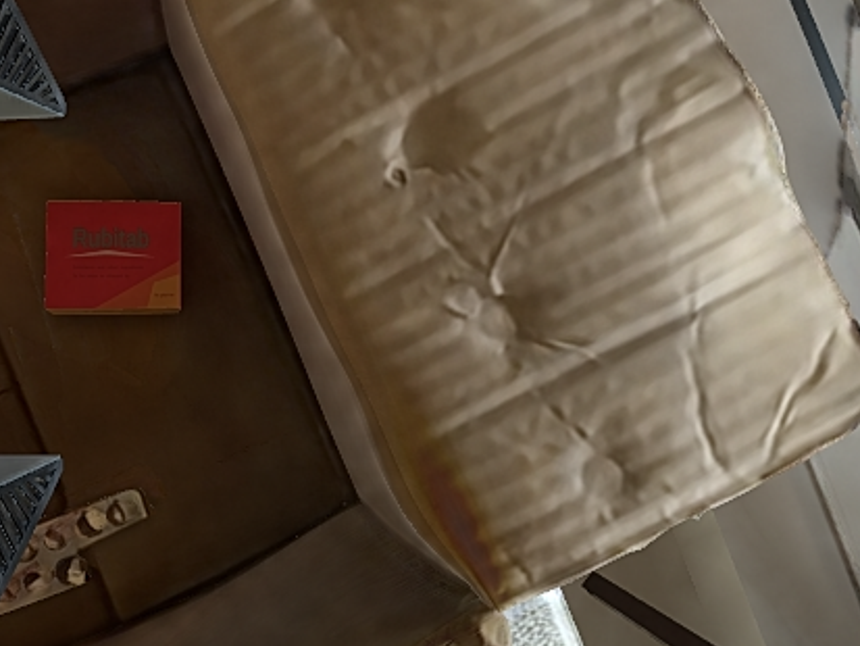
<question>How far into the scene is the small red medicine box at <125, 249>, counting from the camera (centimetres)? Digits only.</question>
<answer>44.6</answer>
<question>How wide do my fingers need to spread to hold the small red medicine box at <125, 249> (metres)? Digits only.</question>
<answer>0.065</answer>
